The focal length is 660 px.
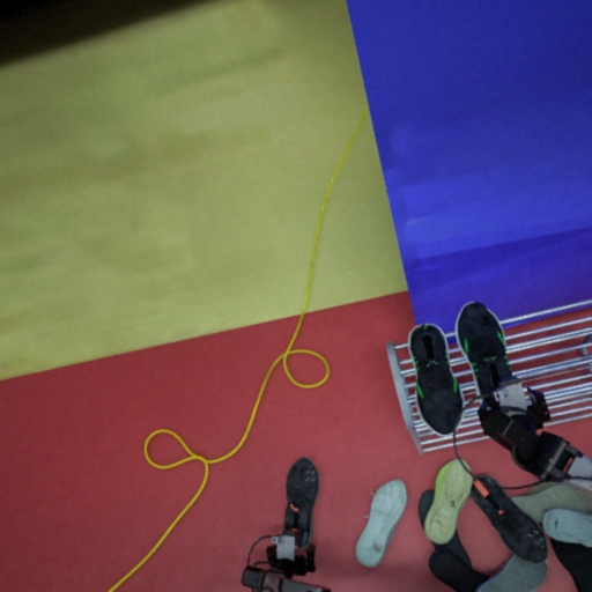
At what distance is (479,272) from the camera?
1579 millimetres

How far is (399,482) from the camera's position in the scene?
2.05 meters

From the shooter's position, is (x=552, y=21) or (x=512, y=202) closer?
(x=552, y=21)

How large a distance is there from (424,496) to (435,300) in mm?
667

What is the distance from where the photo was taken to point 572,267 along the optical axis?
1.66 m

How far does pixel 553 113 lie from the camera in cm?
104.4

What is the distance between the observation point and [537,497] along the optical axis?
1.91 meters

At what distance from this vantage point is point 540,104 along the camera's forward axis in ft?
3.34

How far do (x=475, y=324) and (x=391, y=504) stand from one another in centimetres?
71.5

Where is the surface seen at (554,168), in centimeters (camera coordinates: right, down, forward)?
(47.0, -23.2, 119.6)

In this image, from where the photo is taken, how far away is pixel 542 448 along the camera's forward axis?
4.104 feet

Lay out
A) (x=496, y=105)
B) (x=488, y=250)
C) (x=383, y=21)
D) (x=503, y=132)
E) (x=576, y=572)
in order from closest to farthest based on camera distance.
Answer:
(x=383, y=21) < (x=496, y=105) < (x=503, y=132) < (x=488, y=250) < (x=576, y=572)

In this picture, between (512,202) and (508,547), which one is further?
(508,547)

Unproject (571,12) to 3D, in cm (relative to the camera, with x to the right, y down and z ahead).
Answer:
(35.6, -36.6, 84.9)

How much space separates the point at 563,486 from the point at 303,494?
2.538 ft

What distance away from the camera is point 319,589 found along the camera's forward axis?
5.046ft

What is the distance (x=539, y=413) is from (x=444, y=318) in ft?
1.58
